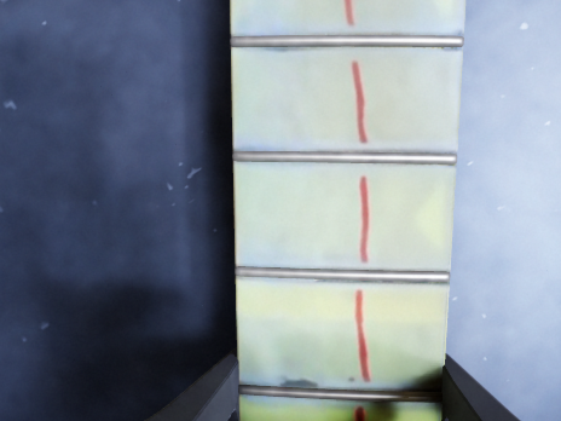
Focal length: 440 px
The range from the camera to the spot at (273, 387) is 0.100 m.
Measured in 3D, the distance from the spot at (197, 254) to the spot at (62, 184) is 0.049 m.
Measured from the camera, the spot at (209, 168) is 0.138 m away.
